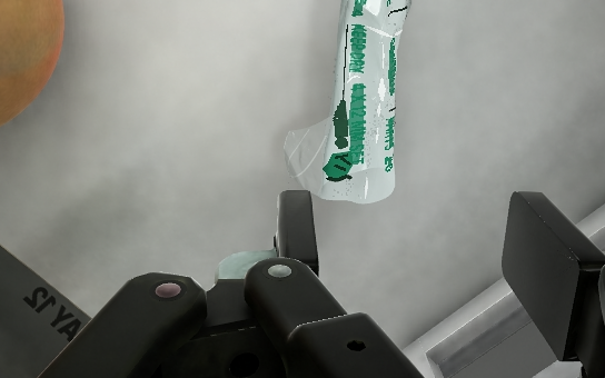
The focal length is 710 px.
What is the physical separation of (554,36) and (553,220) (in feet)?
0.407

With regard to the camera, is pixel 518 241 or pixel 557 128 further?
pixel 557 128

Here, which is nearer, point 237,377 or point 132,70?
point 237,377

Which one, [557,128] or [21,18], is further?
[557,128]

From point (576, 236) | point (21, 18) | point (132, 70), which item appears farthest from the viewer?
point (132, 70)

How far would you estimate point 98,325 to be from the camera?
10.2 centimetres

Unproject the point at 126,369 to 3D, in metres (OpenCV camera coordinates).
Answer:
(-0.023, 0.024, 0.093)

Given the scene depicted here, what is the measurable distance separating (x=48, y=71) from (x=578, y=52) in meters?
0.179

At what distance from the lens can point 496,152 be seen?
0.264 meters

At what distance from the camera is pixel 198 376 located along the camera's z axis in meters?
0.113

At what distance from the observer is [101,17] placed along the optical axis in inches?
9.18

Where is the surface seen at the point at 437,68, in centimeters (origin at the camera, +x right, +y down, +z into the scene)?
(4.8, -4.2, 25.0)

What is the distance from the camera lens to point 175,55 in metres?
0.240

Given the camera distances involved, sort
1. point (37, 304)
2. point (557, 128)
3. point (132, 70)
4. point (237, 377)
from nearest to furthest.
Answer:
point (237, 377) < point (132, 70) < point (557, 128) < point (37, 304)

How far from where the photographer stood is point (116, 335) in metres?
0.100

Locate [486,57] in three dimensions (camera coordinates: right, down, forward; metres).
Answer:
(0.065, -0.046, 0.250)

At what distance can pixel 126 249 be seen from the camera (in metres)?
0.266

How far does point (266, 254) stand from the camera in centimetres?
13.6

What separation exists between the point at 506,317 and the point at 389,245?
0.186 ft

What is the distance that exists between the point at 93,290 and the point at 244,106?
94 mm

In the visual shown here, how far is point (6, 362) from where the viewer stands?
846 mm

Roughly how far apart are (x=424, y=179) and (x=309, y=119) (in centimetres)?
5.0

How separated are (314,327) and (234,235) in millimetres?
174
